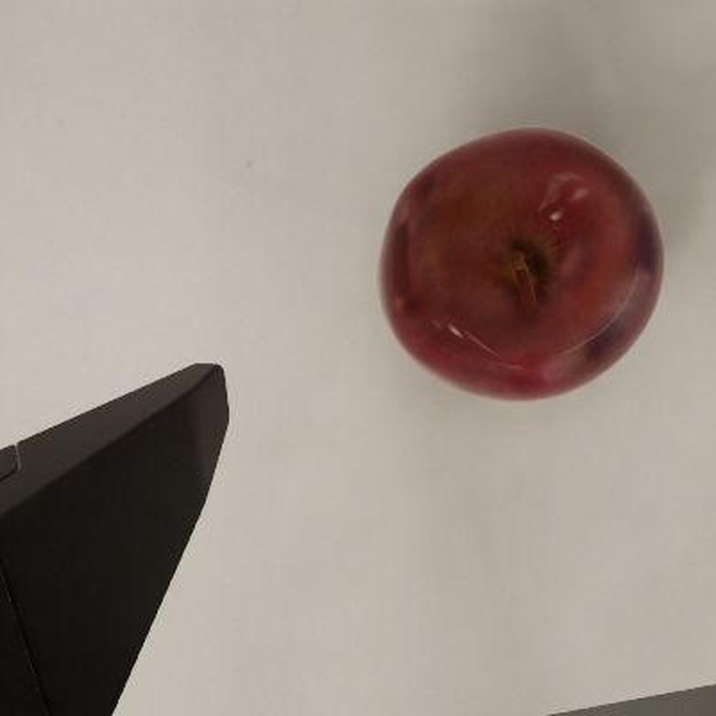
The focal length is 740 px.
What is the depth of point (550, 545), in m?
0.25
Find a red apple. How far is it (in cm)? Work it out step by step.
Position in the image: (536, 231)
Edges: (418, 366), (620, 163)
Span in the image = √((620 - 418)² + (366 - 163)²) = 286 px
Actual span ≈ 7.0 cm
Distance = focal length · actual span / span in the image = 740 · 7.0 / 286 = 18.1 cm
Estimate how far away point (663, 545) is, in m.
0.25
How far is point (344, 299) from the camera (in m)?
0.26
